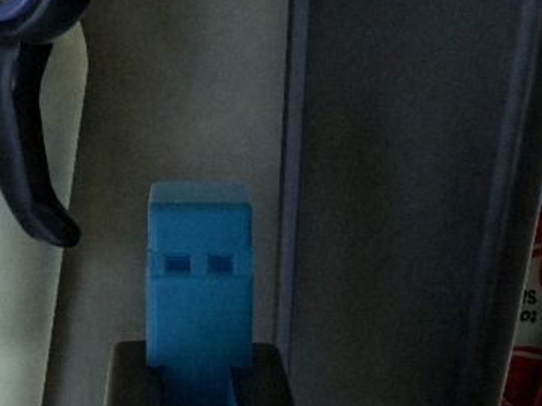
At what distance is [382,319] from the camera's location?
4.94 inches

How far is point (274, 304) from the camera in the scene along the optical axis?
0.152 meters

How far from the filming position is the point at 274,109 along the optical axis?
0.142 meters

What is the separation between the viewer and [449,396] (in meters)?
0.113

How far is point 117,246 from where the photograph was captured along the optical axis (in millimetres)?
146

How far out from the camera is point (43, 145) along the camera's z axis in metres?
0.098

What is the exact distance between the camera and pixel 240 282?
114mm

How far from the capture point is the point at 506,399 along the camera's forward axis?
17.1 centimetres

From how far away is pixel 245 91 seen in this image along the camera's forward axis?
14.0cm
